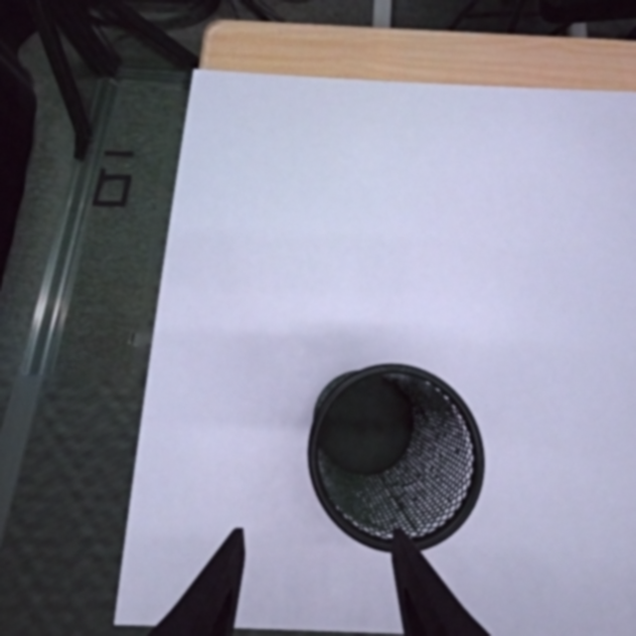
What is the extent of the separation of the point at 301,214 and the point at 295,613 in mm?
328

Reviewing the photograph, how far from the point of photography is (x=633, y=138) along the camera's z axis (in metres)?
0.293

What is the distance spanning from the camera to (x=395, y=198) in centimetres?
27.7

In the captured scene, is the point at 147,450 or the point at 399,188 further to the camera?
the point at 399,188

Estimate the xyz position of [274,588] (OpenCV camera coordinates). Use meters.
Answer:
(-0.033, 0.207, 0.219)

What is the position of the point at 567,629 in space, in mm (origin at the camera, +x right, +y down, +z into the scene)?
(189, 236, 216)

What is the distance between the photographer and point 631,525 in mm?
229

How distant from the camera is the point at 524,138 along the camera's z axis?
29.2 centimetres

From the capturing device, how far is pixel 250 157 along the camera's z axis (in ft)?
0.922

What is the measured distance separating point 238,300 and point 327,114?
213 mm

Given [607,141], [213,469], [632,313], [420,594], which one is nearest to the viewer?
[420,594]

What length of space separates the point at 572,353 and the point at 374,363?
0.177 m

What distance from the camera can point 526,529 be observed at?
22.8 cm

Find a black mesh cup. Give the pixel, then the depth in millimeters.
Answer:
(372, 440), 236 millimeters

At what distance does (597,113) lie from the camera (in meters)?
0.298

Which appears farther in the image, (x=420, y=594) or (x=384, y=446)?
(x=384, y=446)

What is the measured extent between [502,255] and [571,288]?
0.226ft

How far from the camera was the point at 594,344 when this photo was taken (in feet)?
0.837
